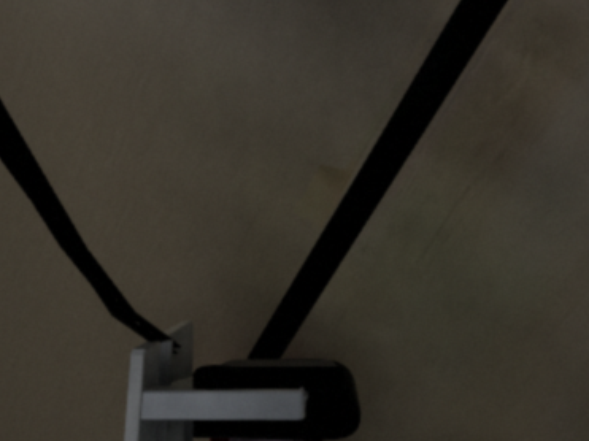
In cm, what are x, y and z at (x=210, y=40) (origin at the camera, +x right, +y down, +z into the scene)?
(-3.6, -7.7, 14.9)

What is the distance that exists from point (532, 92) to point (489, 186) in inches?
1.76

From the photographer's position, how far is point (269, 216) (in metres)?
0.173

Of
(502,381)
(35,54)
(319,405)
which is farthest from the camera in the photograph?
(502,381)

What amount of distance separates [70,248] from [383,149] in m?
0.134

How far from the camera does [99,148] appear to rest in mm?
163

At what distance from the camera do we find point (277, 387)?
83mm

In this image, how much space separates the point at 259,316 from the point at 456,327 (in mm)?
105

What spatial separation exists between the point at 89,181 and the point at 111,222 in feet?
0.071

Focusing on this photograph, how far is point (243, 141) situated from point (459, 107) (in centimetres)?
9.9

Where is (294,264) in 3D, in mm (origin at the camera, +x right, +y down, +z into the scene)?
(0, 22, 181)

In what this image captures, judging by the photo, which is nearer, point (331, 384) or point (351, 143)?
point (331, 384)

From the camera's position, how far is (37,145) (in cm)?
16.2

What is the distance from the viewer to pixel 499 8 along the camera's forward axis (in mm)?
146

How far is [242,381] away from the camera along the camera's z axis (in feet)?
0.274

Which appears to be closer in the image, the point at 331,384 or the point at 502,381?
the point at 331,384

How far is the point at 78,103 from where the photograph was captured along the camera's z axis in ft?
0.514

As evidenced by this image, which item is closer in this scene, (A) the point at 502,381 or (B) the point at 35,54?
(B) the point at 35,54

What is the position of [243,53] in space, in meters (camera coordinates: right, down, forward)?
(-0.022, -0.072, 0.151)

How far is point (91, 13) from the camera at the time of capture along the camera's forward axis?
0.146 m

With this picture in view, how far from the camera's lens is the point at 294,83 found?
0.155 metres

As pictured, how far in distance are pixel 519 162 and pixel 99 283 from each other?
177 millimetres

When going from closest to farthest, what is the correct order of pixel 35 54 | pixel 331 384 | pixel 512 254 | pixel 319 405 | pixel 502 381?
pixel 331 384 < pixel 319 405 < pixel 35 54 < pixel 512 254 < pixel 502 381
